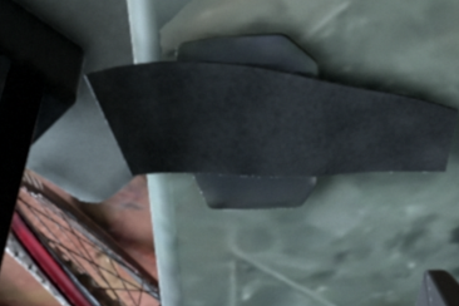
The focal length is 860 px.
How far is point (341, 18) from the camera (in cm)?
23.1
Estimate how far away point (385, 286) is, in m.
0.310
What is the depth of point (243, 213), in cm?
28.1
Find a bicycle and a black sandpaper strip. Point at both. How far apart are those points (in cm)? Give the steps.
Bicycle: pixel (24, 237), depth ~ 85.9 cm
Black sandpaper strip: pixel (410, 133), depth ~ 25.4 cm
Difference in the image plane ~ 26.0 cm
Depth difference = 85.9 - 25.4 = 60.5 cm
Total distance = sqrt(difference in the image plane**2 + depth difference**2) = sqrt(26.0**2 + 60.5**2) = 65.9 cm
